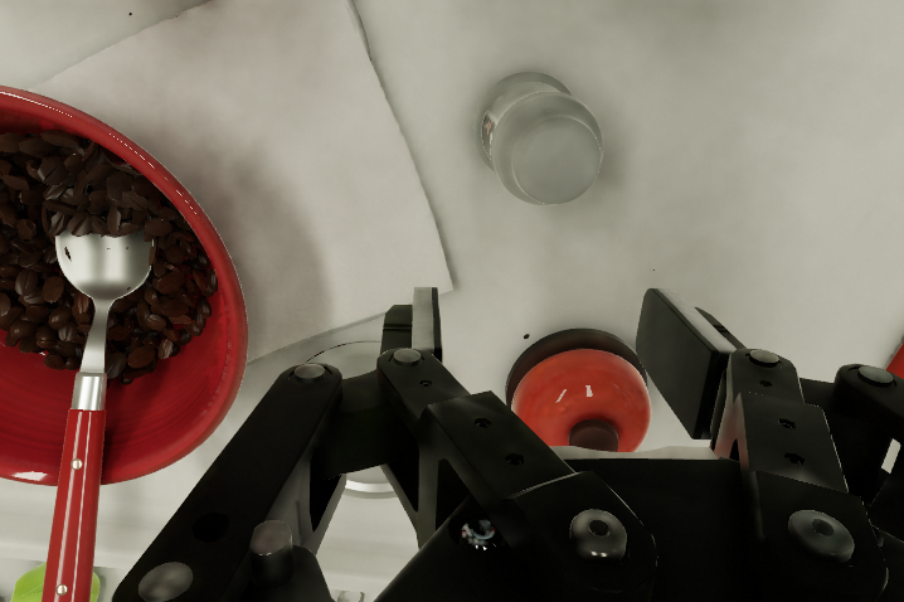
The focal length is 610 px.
Distance from the claw tips to the dark beans located at (171, 277) is estimated at 17 cm.
Seen from the wrist camera, the small grey shaker located at (555, 158) is offset from the fingertips by 1 cm to the right.
To be level with the small grey shaker located at (555, 158), the gripper must still advance 4 cm.
Along where the gripper points, the separation between its tips and the red handled spoon located at (66, 576) is 3 cm.
Relative to where the jaws point in the wrist view, the small grey shaker located at (555, 158) is 4 cm up.
The sideways correction needed to align the end effector with the red handled spoon located at (66, 576) is 17 cm to the left.
To aim directly at the red handled spoon located at (66, 576), the end effector must shift, in its own camera frame, down.
Looking down the gripper's axis, the fingertips are behind point (403, 525) by 12 cm.
